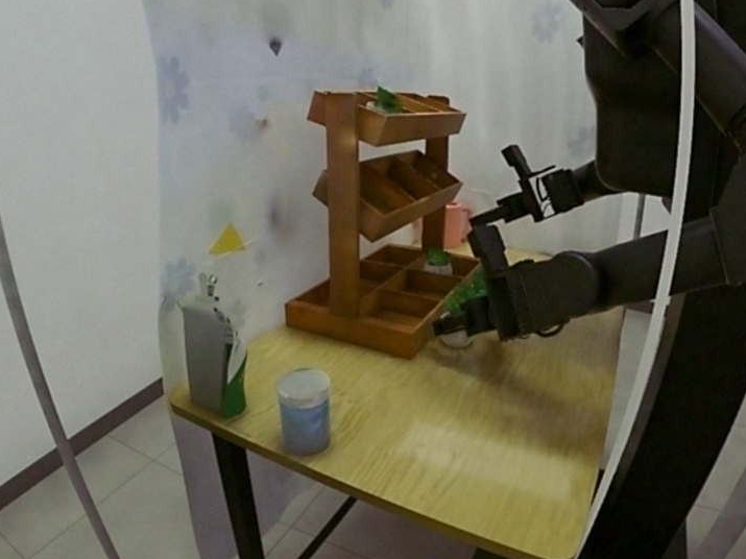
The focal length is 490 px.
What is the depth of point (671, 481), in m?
0.755
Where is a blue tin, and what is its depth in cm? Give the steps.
Position in the image: (314, 421)
Opposite edges: (281, 428), (330, 425)
Size in the image = sqrt((330 - 281)**2 + (428 - 425)**2) = 49 px
Real size ~ 6.0 cm
Distance from the camera = focal length * real size / size in the image = 490 * 6.0 / 49 = 60.0 cm
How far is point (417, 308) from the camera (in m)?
0.902
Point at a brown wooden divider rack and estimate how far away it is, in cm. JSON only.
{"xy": [404, 184], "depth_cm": 94.8}
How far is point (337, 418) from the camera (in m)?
0.657
